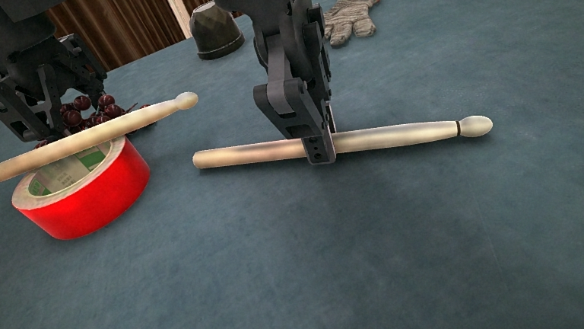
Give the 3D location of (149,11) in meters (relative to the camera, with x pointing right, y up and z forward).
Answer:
(-0.458, 0.490, 1.028)

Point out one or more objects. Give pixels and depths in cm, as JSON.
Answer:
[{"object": "red tape roll", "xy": [95, 177], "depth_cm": 26.0}, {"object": "wooden drumstick", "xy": [357, 138], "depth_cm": 24.5}]

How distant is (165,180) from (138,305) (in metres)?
0.124

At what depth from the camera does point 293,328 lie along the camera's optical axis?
0.170 metres

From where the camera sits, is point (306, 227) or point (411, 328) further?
point (306, 227)

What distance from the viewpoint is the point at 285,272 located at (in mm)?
196

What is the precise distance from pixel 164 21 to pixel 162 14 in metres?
0.021

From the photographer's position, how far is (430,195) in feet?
0.683

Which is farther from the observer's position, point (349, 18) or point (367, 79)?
point (349, 18)

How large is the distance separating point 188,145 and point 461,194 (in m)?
0.259

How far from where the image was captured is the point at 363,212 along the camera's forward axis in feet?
0.699

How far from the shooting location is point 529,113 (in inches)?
9.36

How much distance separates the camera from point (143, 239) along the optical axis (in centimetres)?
25.3

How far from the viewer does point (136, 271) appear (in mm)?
230

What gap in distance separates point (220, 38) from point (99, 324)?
420 millimetres

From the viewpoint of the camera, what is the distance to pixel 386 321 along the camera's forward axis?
0.526ft

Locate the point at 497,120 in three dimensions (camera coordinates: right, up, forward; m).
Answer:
(0.155, 0.033, 0.241)

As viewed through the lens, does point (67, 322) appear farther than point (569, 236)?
Yes
